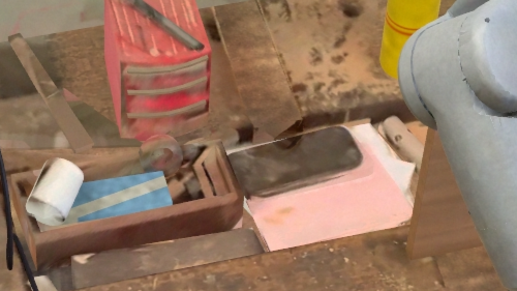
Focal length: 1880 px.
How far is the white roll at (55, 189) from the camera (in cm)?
235.0
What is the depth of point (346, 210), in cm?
240.9
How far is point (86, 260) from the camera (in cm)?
235.1
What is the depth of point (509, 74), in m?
1.697
